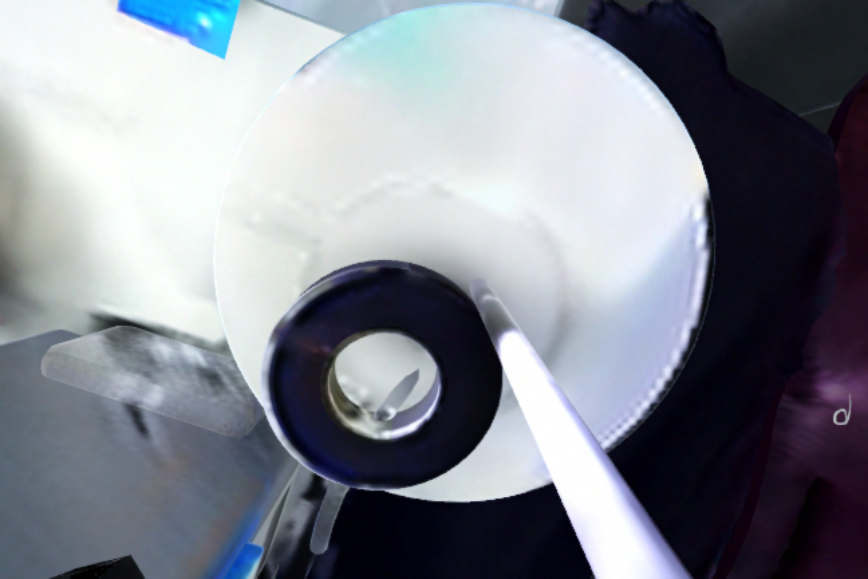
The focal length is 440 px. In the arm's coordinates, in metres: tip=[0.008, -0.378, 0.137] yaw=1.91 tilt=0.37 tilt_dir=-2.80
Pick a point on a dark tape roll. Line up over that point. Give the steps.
Dark tape roll: pixel (316, 408)
Where the gripper would land: (405, 386)
Gap right in the image ~ -0.030 m
Gap up in the image ~ 0.000 m
Image right, in the arm's axes = (cos(yaw), sin(yaw)) = (cos(1.91), sin(1.91)) = (-0.333, 0.943)
Image up, in the arm's axes = (-sin(yaw), cos(yaw)) = (-0.943, -0.333)
Move = gap right * image right + gap up * image up = -0.030 * (-0.333, 0.943) + 0.000 * (-0.943, -0.333) = (0.010, -0.028) m
Goal = tip + move = (0.008, -0.378) + (0.010, -0.028) = (0.018, -0.406) m
Length of the move = sqrt(0.010**2 + (-0.028)**2) = 0.030 m
Lined up before moving (within 0.02 m)? 0.030 >= 0.02, so no
